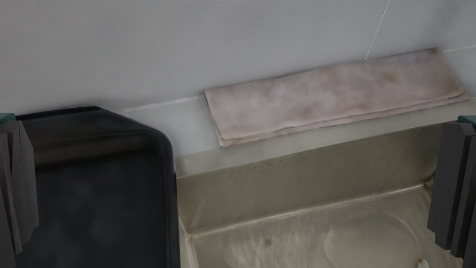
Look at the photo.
- Lateral offset, tool tip to the spot at pixel (101, 36) in inches?
- left 4.7 in
- How far do I shift left or right to line up with the spot at pixel (74, 136) in inches?
- left 6.5 in
- how much sideways and how much vertical for the gripper to target the spot at pixel (295, 180)
Measure in inches.
- right 2.6 in / down 6.7 in
- I need the approach-axis distance from the fingertips to the pink cloth at (236, 109). Measure in inches.
- 13.8 in
- Estimate how much forward motion is left before the fingertips draw level with the spot at pixel (101, 36). Measure in inches.
- 11.2 in
- What depth would a depth sensor at the camera report for the spot at pixel (74, 136) in inches?
- 15.9 in
